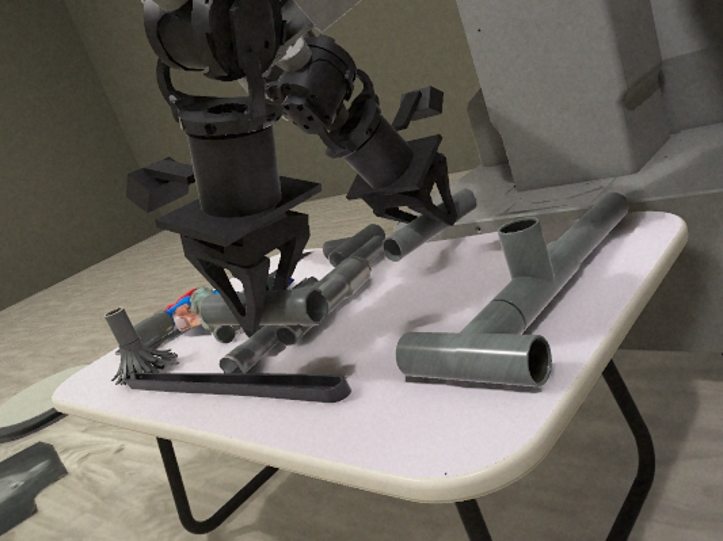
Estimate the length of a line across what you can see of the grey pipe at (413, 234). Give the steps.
True span ≈ 7.0 cm
Edges: (384, 254), (436, 220)
Span in the image = √((436 − 384)² + (254 − 220)²) = 62 px
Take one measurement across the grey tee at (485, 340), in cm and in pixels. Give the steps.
True span ≈ 10.2 cm
Edges: (404, 334), (549, 346)
Span in the image = √((549 − 404)² + (346 − 334)²) = 145 px
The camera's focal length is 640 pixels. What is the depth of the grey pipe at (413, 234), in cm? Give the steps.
Depth = focal length × true span / span in the image = 640 × 7.0 / 62 = 72.3 cm
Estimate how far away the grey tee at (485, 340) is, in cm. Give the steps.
Depth = focal length × true span / span in the image = 640 × 10.2 / 145 = 45.0 cm
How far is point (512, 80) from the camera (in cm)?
83.1
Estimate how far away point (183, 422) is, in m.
0.531
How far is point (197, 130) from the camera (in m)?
0.400
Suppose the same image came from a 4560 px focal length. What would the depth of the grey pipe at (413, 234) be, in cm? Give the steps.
Depth = focal length × true span / span in the image = 4560 × 7.0 / 62 = 514.8 cm
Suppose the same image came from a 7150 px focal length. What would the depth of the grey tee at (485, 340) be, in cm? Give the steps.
Depth = focal length × true span / span in the image = 7150 × 10.2 / 145 = 503.0 cm
